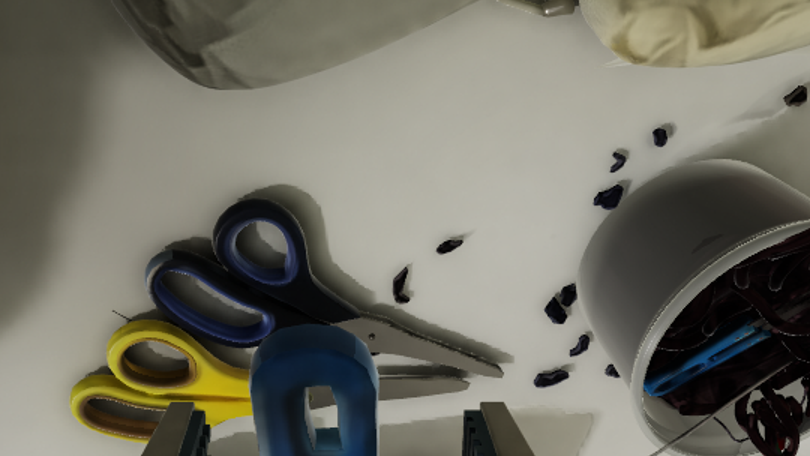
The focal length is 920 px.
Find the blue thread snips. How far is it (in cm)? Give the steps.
Position in the image: (347, 450)
Edge pixels: (256, 438), (379, 436)
Size in the image = sqrt((379 - 256)^2 + (438 - 436)^2) = 123 px
Real size ≈ 2.3 cm
Distance from the camera = focal length * real size / size in the image = 920 * 2.3 / 123 = 17.2 cm
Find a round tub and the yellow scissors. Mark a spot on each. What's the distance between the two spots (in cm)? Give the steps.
Round tub: at (737, 212), depth ≈ 41.8 cm
Yellow scissors: at (129, 387), depth ≈ 45.4 cm
Gap in the image plane ≈ 29.6 cm
Depth gap = 45.4 - 41.8 = 3.6 cm
Straight-line distance = sqrt(gap in the image plane^2 + depth gap^2) = sqrt(29.6^2 + 3.6^2) = 29.8 cm
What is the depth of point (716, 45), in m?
0.360
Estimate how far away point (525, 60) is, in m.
0.411
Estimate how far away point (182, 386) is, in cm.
45.8
